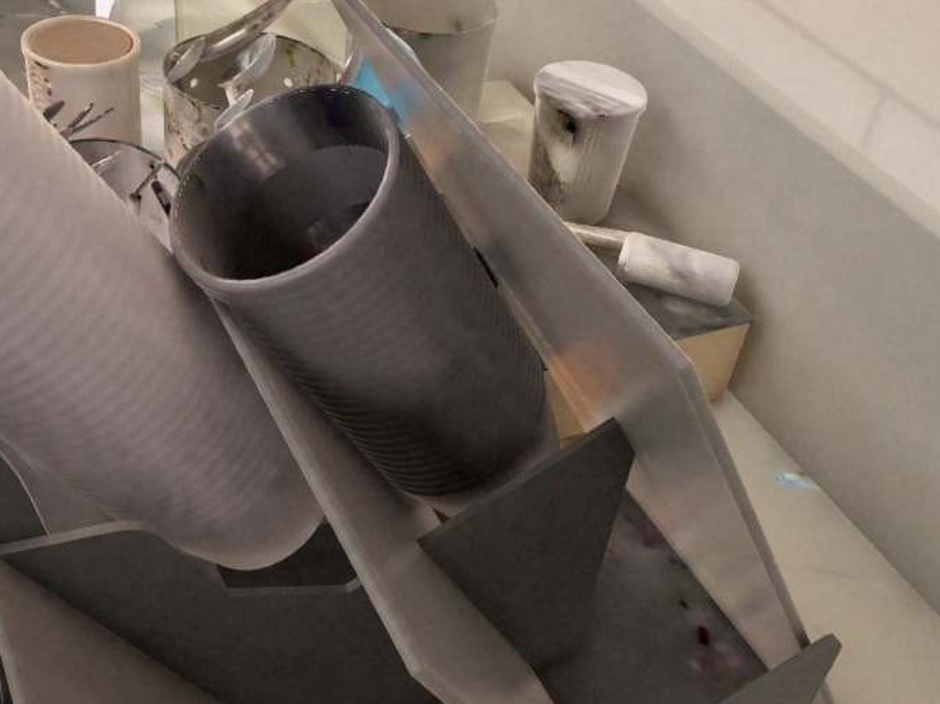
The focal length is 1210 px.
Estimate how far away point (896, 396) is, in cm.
60.8
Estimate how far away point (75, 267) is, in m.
0.35
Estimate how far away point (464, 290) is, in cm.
42.7
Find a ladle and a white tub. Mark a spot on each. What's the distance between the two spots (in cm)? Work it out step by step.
Ladle: pixel (257, 68), depth ≈ 62.1 cm
White tub: pixel (587, 101), depth ≈ 68.5 cm
Difference across the image ≈ 17.6 cm
Depth difference = 68.5 − 62.1 = 6.4 cm
Total distance = √(difference across the image² + depth difference²) = √(17.6² + 6.4²) = 18.7 cm
